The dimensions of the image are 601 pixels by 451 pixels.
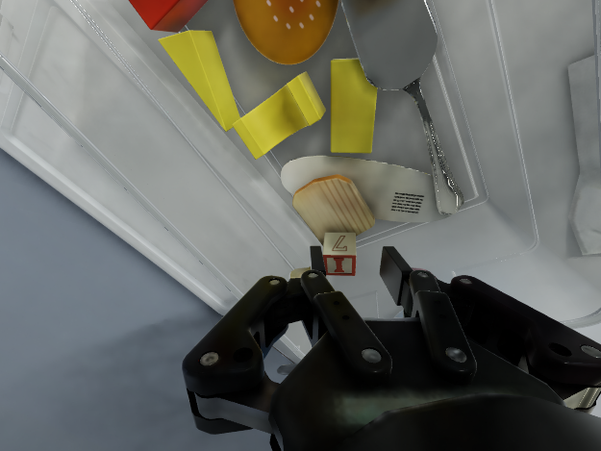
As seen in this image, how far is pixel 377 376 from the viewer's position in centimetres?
6.8

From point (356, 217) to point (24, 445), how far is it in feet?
1.054

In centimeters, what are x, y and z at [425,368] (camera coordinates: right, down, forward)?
(3.9, 4.4, 7.6)

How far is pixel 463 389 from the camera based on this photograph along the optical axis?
6.9 cm

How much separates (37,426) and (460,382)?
318 millimetres

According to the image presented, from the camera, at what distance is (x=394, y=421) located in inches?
1.60

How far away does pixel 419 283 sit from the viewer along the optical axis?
11.9 centimetres

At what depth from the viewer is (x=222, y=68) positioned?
0.682 ft

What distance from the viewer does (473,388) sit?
69 mm

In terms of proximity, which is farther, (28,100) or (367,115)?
(28,100)

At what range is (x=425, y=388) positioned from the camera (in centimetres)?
6.9

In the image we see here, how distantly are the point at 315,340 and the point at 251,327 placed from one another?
0.030m

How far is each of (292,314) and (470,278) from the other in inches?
3.45

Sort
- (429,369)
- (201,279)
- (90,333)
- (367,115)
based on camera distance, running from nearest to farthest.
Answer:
(429,369)
(367,115)
(90,333)
(201,279)

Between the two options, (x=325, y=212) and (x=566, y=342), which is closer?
(x=566, y=342)

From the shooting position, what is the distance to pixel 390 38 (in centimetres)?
16.8

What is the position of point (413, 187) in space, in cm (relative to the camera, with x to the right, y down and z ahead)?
(9.7, -3.1, 22.2)
